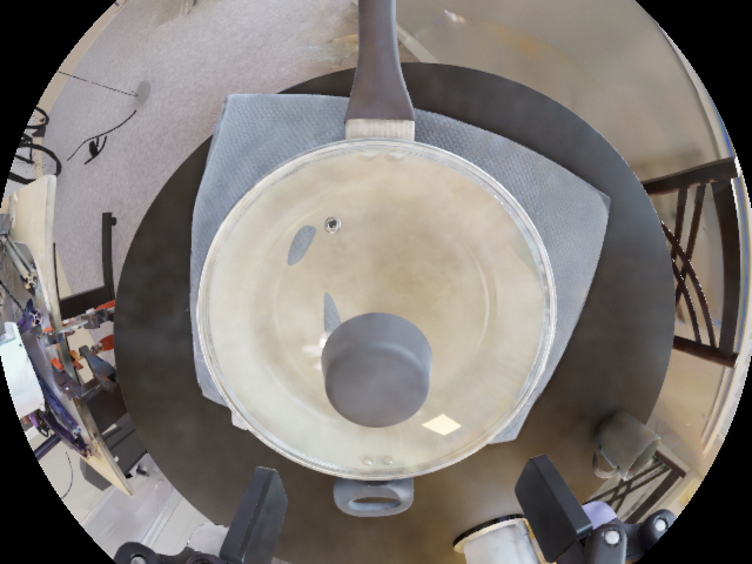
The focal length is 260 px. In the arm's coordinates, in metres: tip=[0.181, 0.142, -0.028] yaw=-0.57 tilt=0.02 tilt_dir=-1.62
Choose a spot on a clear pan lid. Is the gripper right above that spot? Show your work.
Clear pan lid: at (369, 375)
Going straight down, the gripper lands at: (396, 405)
Gap right in the image ≈ -0.013 m
Gap up in the image ≈ 0.018 m
Image right, in the arm's axes = (cos(yaw), sin(yaw)) = (cos(-0.57), sin(-0.57)) = (0.842, -0.540)
Image up, in the arm's axes = (-sin(yaw), cos(yaw)) = (0.540, 0.842)
Move = gap right × image right + gap up × image up = -0.013 × (0.842, -0.540) + 0.018 × (0.540, 0.842) = (-0.001, 0.022) m
Goal = tip + move = (0.181, 0.142) + (-0.001, 0.022) = (0.180, 0.164) m
Distance to move = √((-0.001)² + 0.022²) = 0.022 m
Lined up (within 0.02 m)? 0.022 ≥ 0.02, so no
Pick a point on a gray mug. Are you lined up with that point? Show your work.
Gray mug: at (623, 429)
Going straight down, the gripper lands at: (396, 405)
Gap right in the image ≈ 0.384 m
Gap up in the image ≈ -0.190 m
Image right, in the arm's axes = (cos(yaw), sin(yaw)) = (cos(-0.57), sin(-0.57)) = (0.842, -0.540)
Image up, in the arm's axes = (-sin(yaw), cos(yaw)) = (0.540, 0.842)
Move = gap right × image right + gap up × image up = 0.384 × (0.842, -0.540) + (-0.190) × (0.540, 0.842) = (0.221, -0.367) m
Goal = tip + move = (0.181, 0.142) + (0.221, -0.367) = (0.402, -0.225) m
Distance to move = √(0.221² + (-0.367)²) = 0.428 m
Lined up (within 0.02 m)? 0.428 ≥ 0.02, so no
